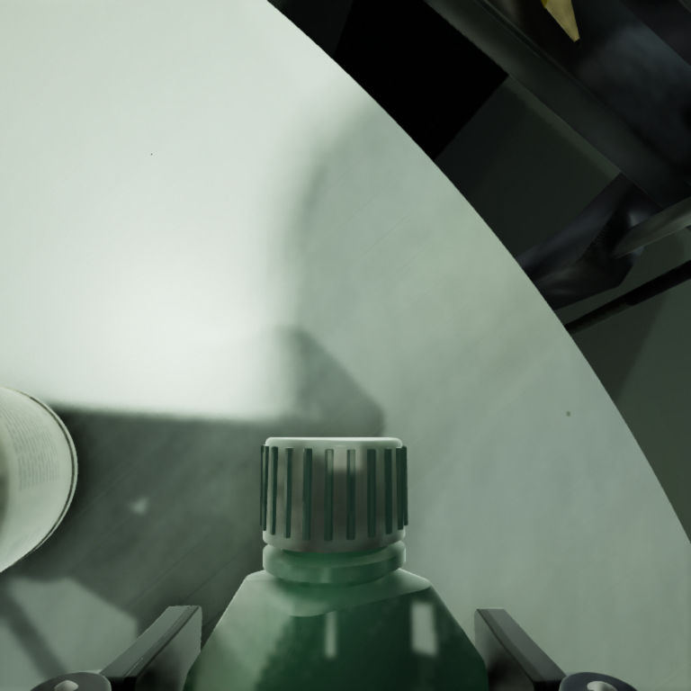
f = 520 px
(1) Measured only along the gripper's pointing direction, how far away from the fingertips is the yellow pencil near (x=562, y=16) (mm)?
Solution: 5 mm
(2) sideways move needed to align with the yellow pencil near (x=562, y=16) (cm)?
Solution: Right by 6.7 cm
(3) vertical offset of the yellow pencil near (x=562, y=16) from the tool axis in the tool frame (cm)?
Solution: Up by 17.1 cm
